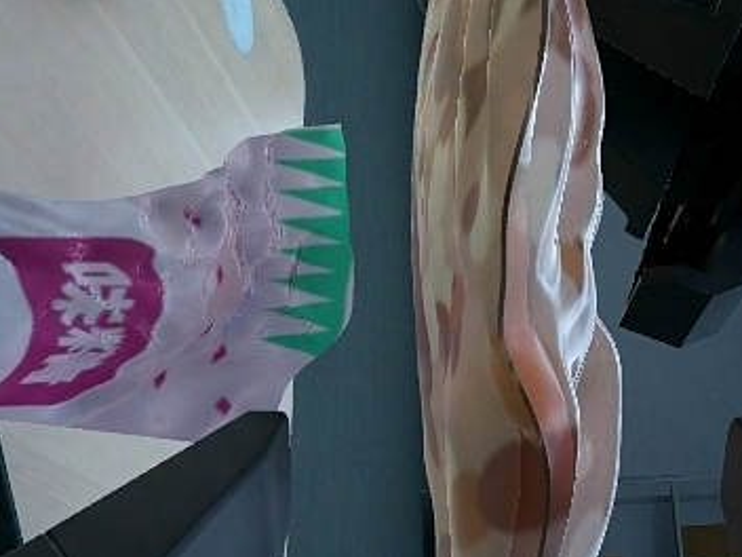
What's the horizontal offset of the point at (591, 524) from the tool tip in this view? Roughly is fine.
right by 1cm

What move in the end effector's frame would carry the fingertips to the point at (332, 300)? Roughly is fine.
left by 4cm, down by 7cm, forward by 23cm

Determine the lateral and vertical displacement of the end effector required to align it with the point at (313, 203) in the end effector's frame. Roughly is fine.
left by 5cm, down by 4cm

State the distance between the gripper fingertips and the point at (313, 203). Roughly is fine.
~25cm

